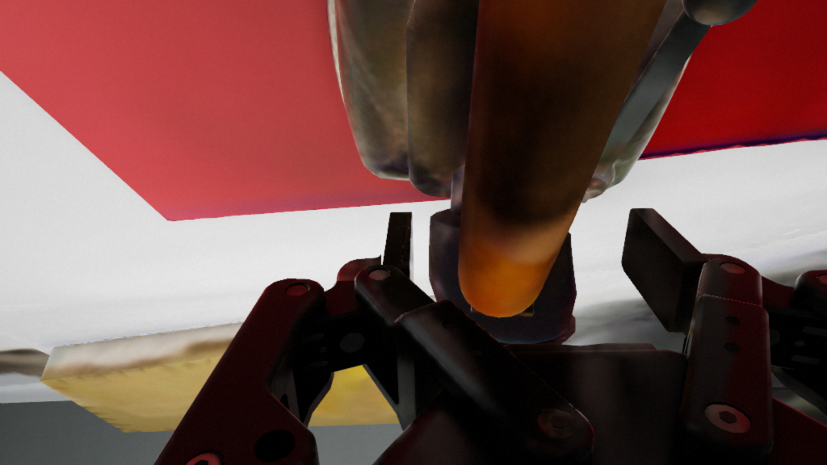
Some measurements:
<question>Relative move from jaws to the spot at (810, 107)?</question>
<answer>163 millimeters right / 18 millimeters up / 106 millimeters forward</answer>
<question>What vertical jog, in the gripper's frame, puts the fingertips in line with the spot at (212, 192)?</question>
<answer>41 millimeters down</answer>
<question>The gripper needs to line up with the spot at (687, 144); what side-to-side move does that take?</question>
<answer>113 millimeters right</answer>
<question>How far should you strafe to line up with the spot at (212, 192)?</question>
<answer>159 millimeters left</answer>
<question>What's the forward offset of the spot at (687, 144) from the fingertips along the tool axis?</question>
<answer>roughly 119 millimeters</answer>
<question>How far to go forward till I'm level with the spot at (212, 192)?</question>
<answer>roughly 136 millimeters</answer>
